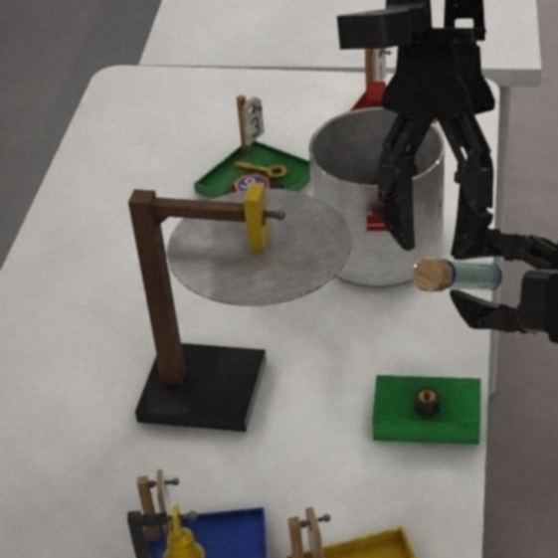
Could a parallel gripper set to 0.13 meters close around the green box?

yes

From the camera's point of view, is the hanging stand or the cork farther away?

the hanging stand

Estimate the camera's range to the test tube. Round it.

1.2 meters

